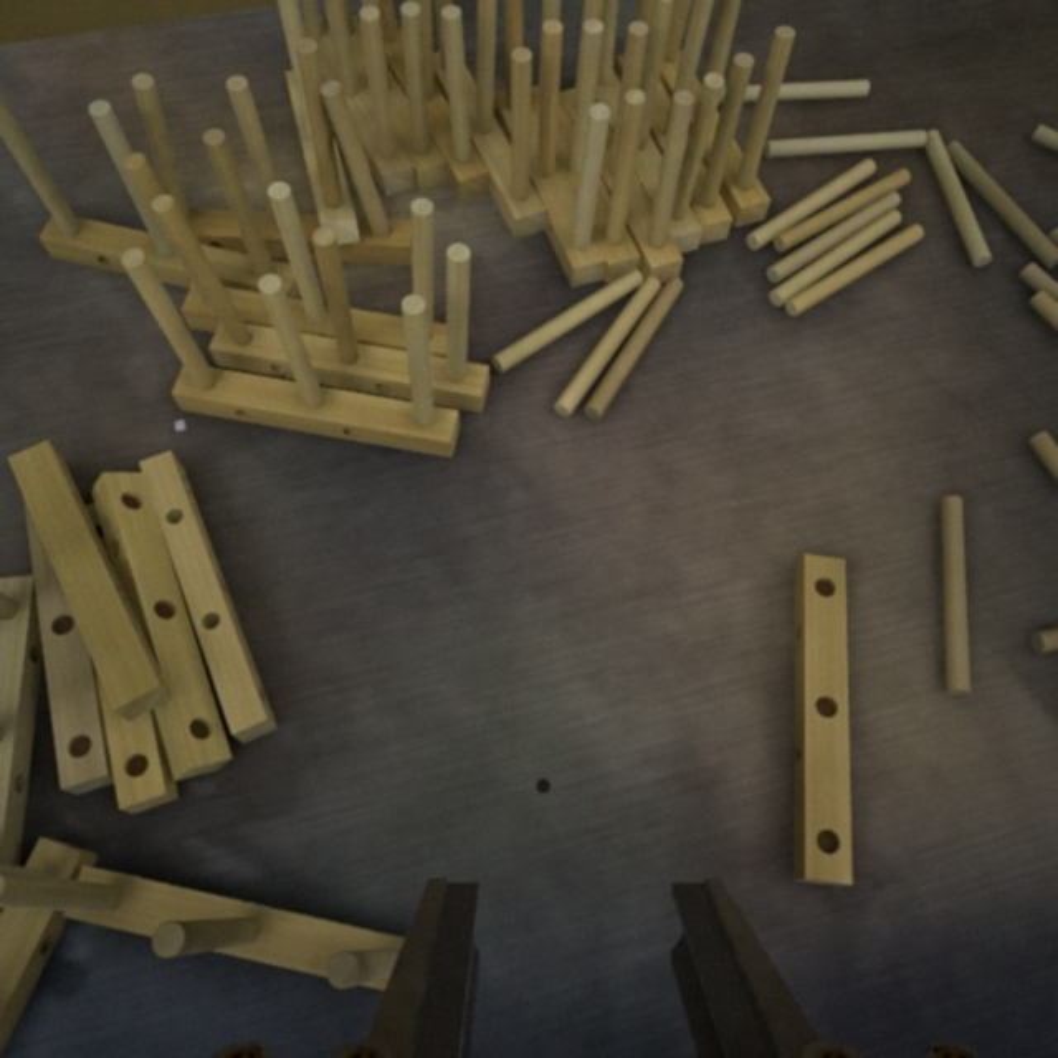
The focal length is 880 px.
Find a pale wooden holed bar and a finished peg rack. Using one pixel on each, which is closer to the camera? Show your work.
Pale wooden holed bar: pixel (829, 650), depth ~ 37.3 cm
Finished peg rack: pixel (367, 374), depth ~ 42.4 cm
Compare the depths: 37.3 < 42.4
Answer: pale wooden holed bar
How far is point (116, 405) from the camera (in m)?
0.431
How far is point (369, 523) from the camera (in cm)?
40.8
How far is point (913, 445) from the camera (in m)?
0.433
